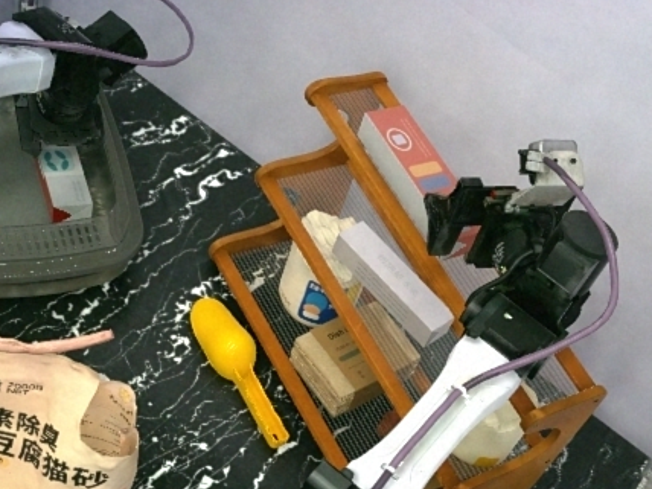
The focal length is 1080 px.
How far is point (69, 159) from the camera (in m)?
1.39
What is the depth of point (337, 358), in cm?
134.3
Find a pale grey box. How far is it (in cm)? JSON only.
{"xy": [389, 290], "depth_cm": 128.0}
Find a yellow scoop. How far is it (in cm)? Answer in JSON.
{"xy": [230, 346], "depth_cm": 133.2}
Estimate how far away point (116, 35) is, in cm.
123.3
